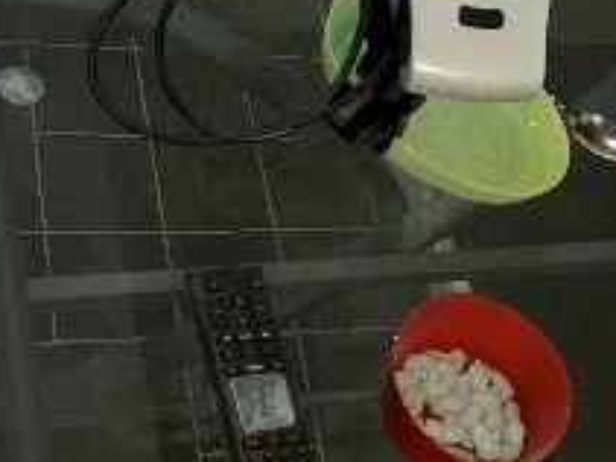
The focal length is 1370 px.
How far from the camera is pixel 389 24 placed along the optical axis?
2.155ft

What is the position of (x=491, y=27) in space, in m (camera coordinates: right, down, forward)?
(0.082, -0.091, 0.611)

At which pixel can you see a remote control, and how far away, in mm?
(237, 366), 817 mm

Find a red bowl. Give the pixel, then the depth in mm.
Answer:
(442,331), 883 mm

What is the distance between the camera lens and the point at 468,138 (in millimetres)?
894

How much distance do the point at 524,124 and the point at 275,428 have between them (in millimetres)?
286

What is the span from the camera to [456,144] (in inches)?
34.72

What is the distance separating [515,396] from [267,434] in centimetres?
18.1

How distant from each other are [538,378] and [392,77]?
0.860ft

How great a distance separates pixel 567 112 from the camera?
1043 mm

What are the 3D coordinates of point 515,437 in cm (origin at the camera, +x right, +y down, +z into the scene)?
(13.0, 13.0, 86.5)

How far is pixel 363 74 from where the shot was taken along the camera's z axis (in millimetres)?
716

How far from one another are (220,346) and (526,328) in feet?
0.642

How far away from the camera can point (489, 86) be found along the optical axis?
61.1 cm

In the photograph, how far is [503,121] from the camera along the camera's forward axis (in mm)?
931

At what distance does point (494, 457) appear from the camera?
2.815 feet
